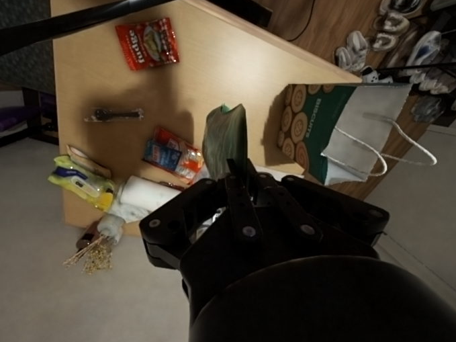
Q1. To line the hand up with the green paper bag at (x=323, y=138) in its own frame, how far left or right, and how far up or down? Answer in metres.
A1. Go 0.226 m to the right and 0.026 m down.

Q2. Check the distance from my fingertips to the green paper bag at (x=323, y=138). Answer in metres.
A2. Looks like 0.305 m.

